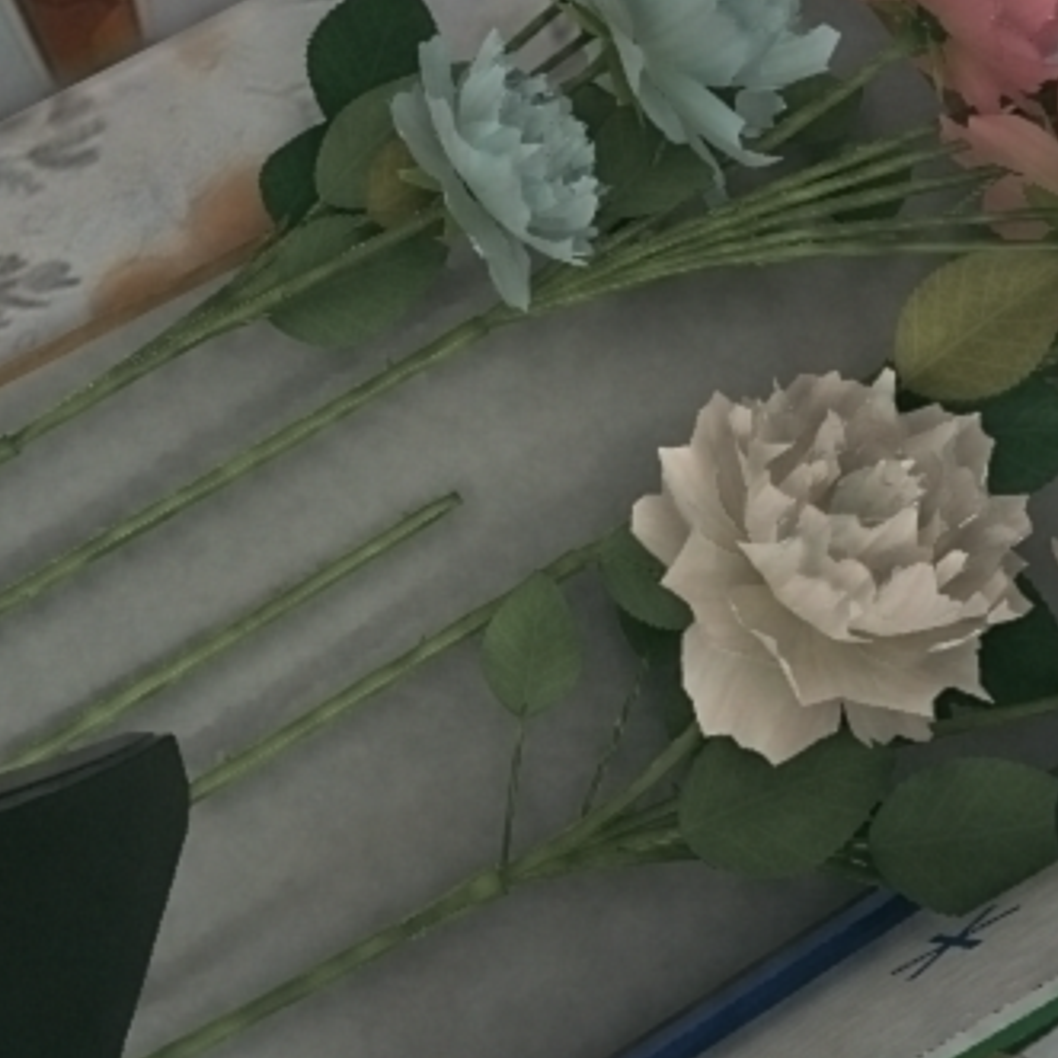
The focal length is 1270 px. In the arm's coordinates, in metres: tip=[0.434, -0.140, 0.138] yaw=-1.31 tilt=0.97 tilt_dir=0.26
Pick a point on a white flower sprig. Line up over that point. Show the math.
White flower sprig: pixel (775, 509)
Going straight down, the gripper lands at: (587, 816)
Gap right in the picture ≈ 0.035 m
Gap up in the picture ≈ 0.053 m
Picture right, in the arm's axes = (cos(yaw), sin(yaw)) = (cos(-1.31), sin(-1.31)) = (0.258, -0.966)
Picture up, in the arm's axes = (-sin(yaw), cos(yaw)) = (0.966, 0.258)
Move = gap right × picture right + gap up × picture up = 0.035 × (0.258, -0.966) + 0.053 × (0.966, 0.258) = (0.060, -0.020) m
Target = tip + move = (0.434, -0.140) + (0.060, -0.020) = (0.494, -0.160) m
Length of the move = √(0.060² + (-0.020)²) = 0.063 m
Lined up already (within 0.02 m)? 0.063 ≥ 0.02, so no
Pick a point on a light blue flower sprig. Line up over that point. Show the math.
Light blue flower sprig: pixel (401, 103)
Going straight down, the gripper lands at: (587, 816)
Gap right in the picture ≈ -0.045 m
Gap up in the picture ≈ 0.158 m
Picture right, in the arm's axes = (cos(yaw), sin(yaw)) = (cos(-1.31), sin(-1.31)) = (0.258, -0.966)
Picture up, in the arm's axes = (-sin(yaw), cos(yaw)) = (0.966, 0.258)
Move = gap right × picture right + gap up × picture up = -0.045 × (0.258, -0.966) + 0.158 × (0.966, 0.258) = (0.141, 0.084) m
Target = tip + move = (0.434, -0.140) + (0.141, 0.084) = (0.575, -0.056) m
Length of the move = √(0.141² + 0.084²) = 0.164 m
Lined up already (within 0.02 m)? 0.164 ≥ 0.02, so no
